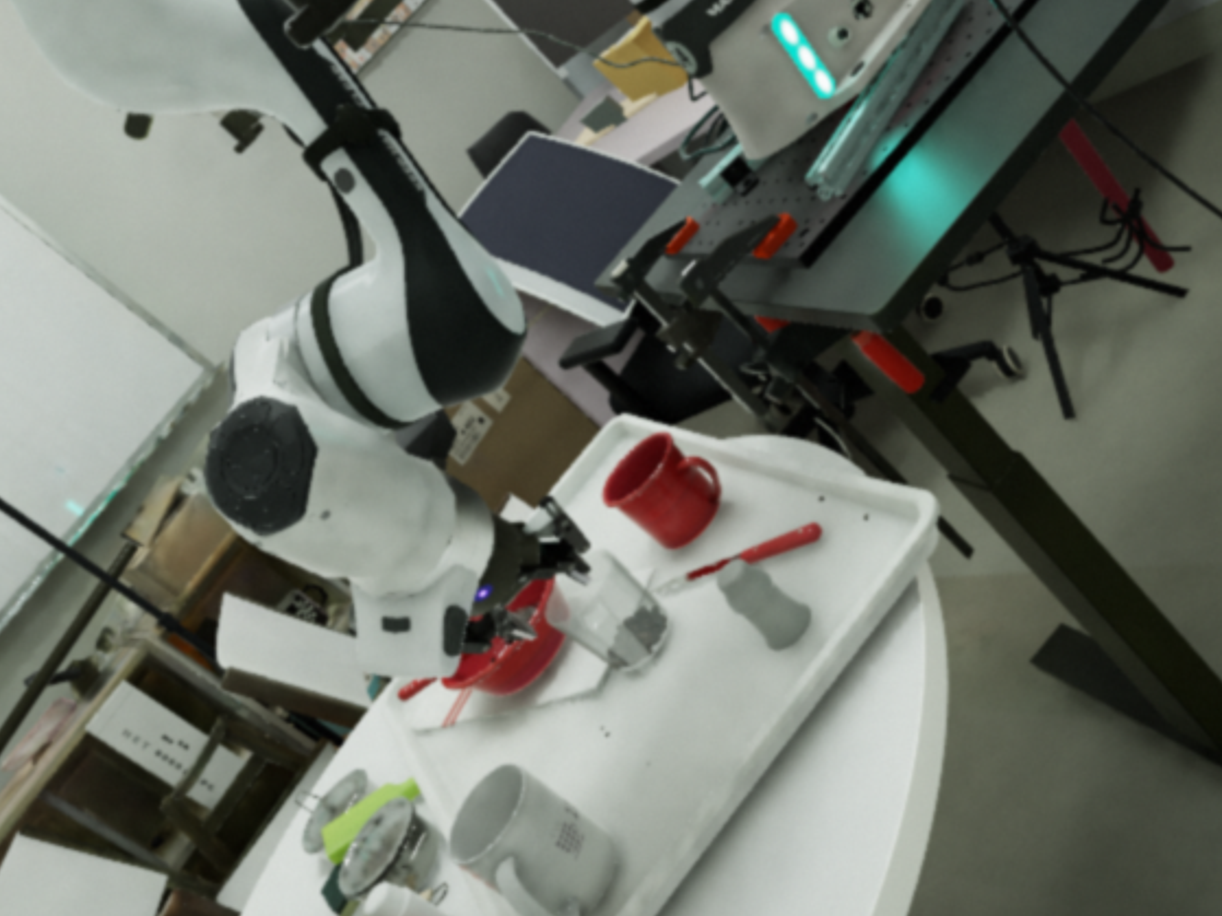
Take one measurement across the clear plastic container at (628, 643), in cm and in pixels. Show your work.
Real size ~ 7.4 cm
Edge pixels: (581, 645), (642, 584)
Apparent size = sqrt((642 - 581)**2 + (645 - 584)**2) = 86 px
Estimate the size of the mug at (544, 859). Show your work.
Real size ~ 12.3 cm
Edge pixels: (465, 800), (598, 900)
Apparent size = sqrt((598 - 465)**2 + (900 - 800)**2) = 166 px
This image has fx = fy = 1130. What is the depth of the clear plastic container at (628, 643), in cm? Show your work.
Depth = focal length * real size / apparent size = 1130 * 7.4 / 86 = 97.2 cm
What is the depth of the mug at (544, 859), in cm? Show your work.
Depth = focal length * real size / apparent size = 1130 * 12.3 / 166 = 83.7 cm
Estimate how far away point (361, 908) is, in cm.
107.7
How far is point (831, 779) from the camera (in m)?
0.728
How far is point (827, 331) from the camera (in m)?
0.926
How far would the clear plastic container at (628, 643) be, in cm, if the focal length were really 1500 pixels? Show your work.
Depth = focal length * real size / apparent size = 1500 * 7.4 / 86 = 129.1 cm
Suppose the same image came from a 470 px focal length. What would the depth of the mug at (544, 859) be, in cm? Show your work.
Depth = focal length * real size / apparent size = 470 * 12.3 / 166 = 34.8 cm
